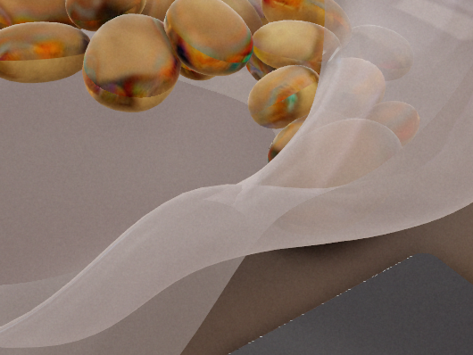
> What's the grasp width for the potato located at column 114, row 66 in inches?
approx. 2.2 in
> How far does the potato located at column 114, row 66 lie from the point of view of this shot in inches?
approx. 22.6 in
